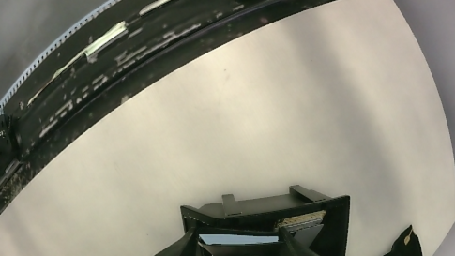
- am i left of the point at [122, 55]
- no
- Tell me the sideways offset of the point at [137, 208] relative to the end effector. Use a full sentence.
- The lateral move that lines the hand up with the point at [137, 208] is 0.13 m left.
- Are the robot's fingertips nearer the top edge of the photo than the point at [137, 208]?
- No.
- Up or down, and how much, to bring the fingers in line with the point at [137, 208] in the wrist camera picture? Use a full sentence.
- To bring the jaws onto the point at [137, 208] vertically in the wrist view, the gripper should travel 0.01 m up.
